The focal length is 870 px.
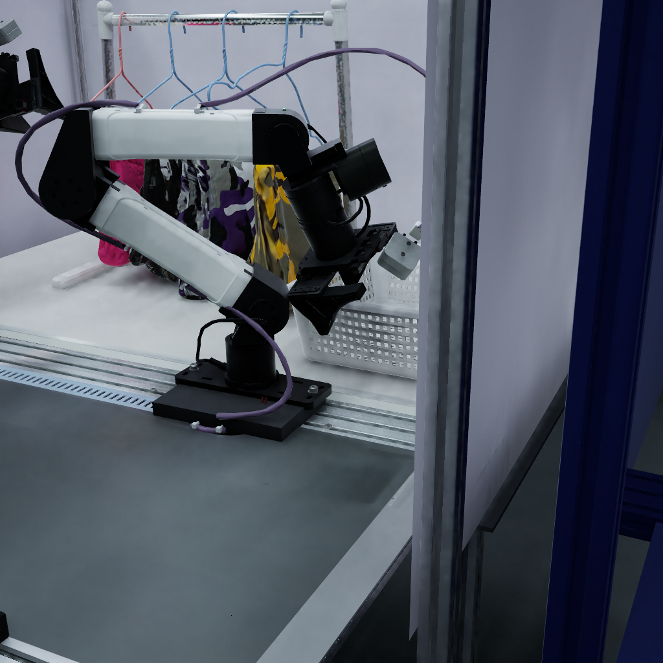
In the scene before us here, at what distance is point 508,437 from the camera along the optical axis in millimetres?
1047

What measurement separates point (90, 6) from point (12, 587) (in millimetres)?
1573

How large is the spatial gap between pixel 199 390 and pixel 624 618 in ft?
4.02

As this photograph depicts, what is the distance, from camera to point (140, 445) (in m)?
1.00

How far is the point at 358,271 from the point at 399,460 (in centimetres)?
23.0

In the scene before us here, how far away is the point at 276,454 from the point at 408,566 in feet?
3.82

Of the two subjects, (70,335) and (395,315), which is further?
(70,335)

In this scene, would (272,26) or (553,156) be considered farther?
(272,26)

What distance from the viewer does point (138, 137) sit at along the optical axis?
3.214 ft

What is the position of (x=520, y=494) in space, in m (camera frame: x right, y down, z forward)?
(0.507, 0.438, 2.335)

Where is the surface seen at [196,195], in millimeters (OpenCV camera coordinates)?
(-222, -223, 1428)

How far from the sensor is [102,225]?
1007 mm

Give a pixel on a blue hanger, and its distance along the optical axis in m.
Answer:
(284, 54), 1.367 m

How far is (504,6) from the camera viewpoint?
76.9 centimetres

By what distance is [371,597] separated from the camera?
77.1cm

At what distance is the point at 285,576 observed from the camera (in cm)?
76.7

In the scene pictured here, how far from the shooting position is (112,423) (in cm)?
105.7

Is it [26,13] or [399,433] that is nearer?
[399,433]
